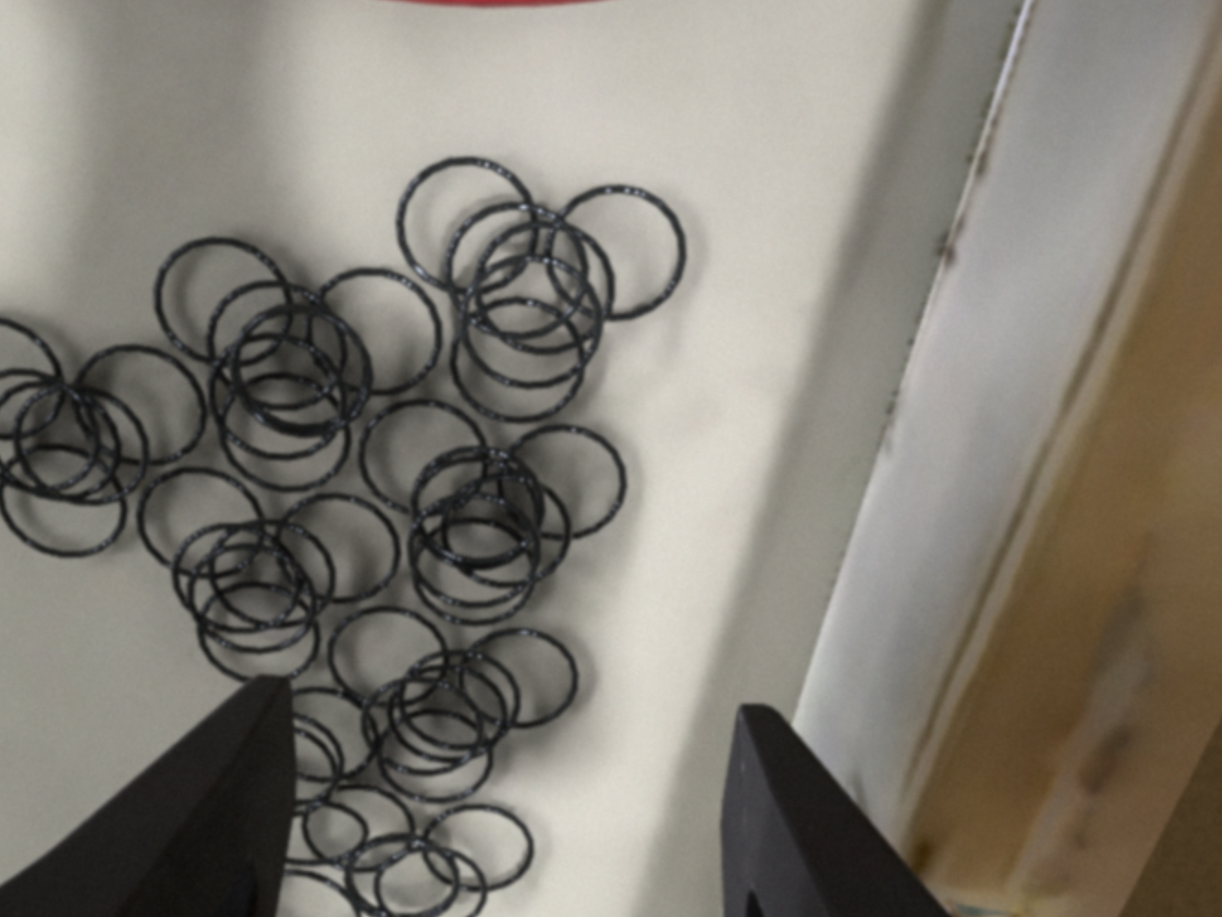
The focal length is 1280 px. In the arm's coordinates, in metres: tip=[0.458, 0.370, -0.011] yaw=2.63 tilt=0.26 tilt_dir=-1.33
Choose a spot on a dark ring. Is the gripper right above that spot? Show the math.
Dark ring: pixel (273, 649)
Spot straight below the gripper: (634, 438)
Gap right in the image: about -0.049 m
Gap up in the image: about -0.033 m
Image right, in the arm's axes = (cos(yaw), sin(yaw)) = (cos(2.63), sin(2.63)) = (-0.872, 0.490)
Image up, in the arm's axes = (-sin(yaw), cos(yaw)) = (-0.490, -0.872)
Move = gap right * image right + gap up * image up = -0.049 * (-0.872, 0.490) + (-0.033) * (-0.490, -0.872) = (0.059, 0.005) m
Goal = tip + move = (0.458, 0.370) + (0.059, 0.005) = (0.517, 0.375) m
Distance to move = sqrt(0.059^2 + 0.005^2) = 0.059 m
Lined up (within 0.02 m)? 0.059 >= 0.02, so no
